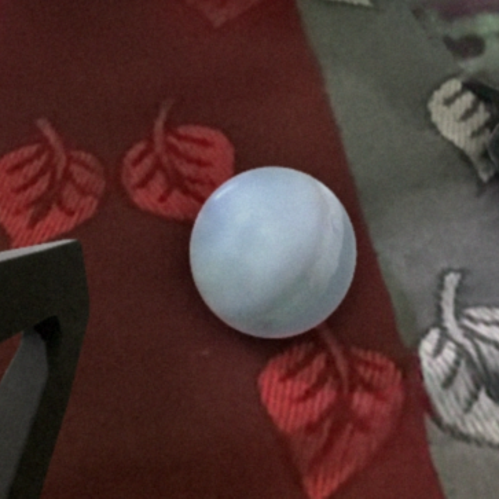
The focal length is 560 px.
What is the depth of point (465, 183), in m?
0.232
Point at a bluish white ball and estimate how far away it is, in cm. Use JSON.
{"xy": [271, 259], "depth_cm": 17.3}
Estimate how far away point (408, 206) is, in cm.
22.8
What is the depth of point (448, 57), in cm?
25.1
